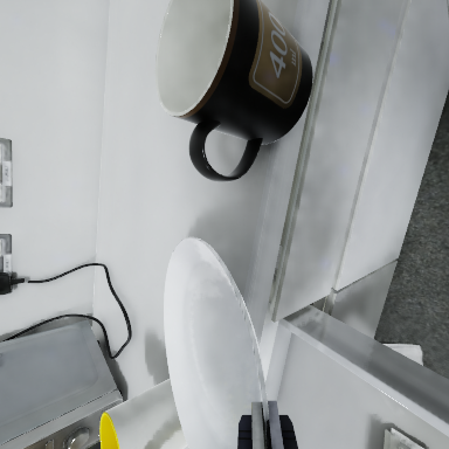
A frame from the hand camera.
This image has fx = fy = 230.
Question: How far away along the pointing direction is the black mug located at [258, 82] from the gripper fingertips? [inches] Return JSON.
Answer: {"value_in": 1.0}

